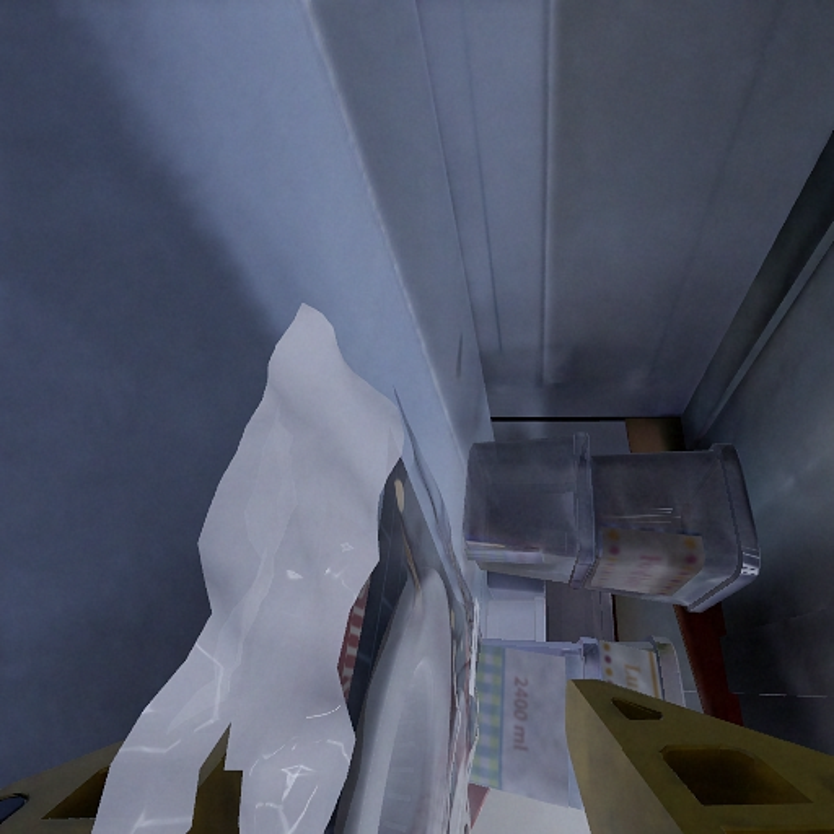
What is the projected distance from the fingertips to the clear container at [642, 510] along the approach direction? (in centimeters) The clear container at [642, 510]: 35.7 cm.
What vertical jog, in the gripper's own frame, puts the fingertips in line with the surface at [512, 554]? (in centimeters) The gripper's vertical error to the surface at [512, 554], expressed in its own frame, is 19.3 cm down.
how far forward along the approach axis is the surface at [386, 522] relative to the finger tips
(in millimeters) 17 mm forward.
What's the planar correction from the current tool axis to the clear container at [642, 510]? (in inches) Aligning the claw with the clear container at [642, 510] in gripper coordinates takes 8.5 in to the right and 5.3 in down.
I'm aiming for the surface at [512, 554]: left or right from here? Hmm, right.
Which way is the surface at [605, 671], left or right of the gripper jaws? It's right for the surface at [605, 671].
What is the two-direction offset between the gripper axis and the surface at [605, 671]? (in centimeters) The in-plane displacement from the gripper axis to the surface at [605, 671] amounts to 16.9 cm to the right and 27.2 cm down.
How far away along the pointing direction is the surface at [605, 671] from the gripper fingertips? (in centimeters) Roughly 29.5 cm ahead of the tips.
